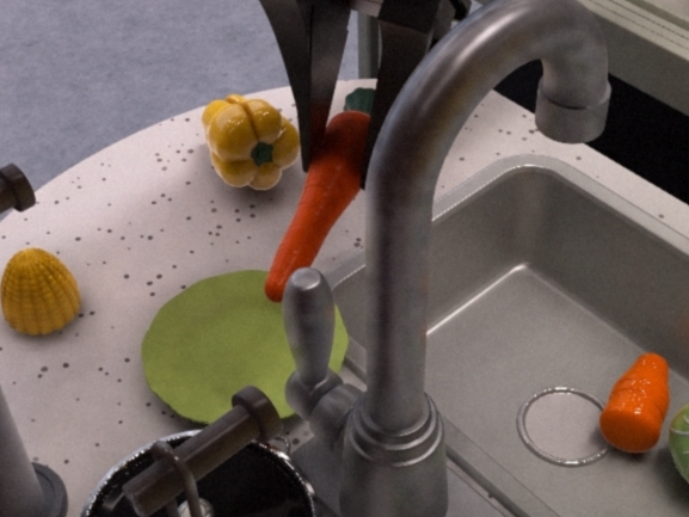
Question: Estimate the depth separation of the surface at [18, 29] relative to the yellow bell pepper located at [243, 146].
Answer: 1.138 meters.

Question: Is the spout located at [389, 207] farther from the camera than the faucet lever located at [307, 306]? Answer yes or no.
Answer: No.

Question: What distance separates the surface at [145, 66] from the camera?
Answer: 1.660 meters.

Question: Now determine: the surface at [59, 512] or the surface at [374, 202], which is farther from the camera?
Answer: The surface at [59, 512].

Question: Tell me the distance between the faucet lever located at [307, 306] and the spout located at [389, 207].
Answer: 0.100 meters.

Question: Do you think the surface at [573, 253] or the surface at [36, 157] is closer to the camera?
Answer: The surface at [573, 253].

